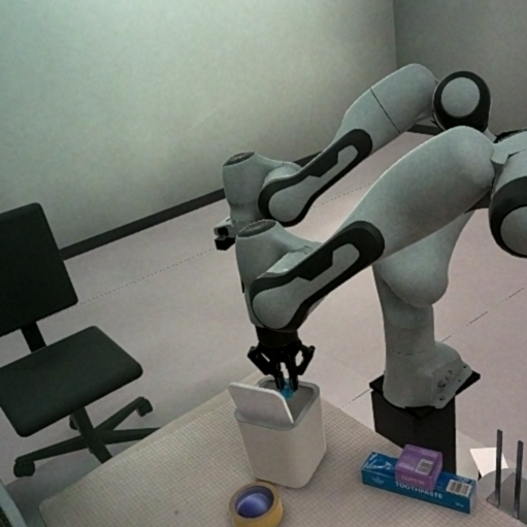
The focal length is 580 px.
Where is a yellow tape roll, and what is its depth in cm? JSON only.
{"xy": [264, 521], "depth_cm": 106.6}
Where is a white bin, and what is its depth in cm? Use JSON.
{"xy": [268, 440], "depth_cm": 111.1}
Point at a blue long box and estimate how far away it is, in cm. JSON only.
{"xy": [453, 492], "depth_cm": 105.9}
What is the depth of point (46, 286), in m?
2.21
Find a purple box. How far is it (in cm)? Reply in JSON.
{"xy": [428, 463], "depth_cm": 107.8}
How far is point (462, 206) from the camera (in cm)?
75.0
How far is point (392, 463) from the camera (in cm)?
113.6
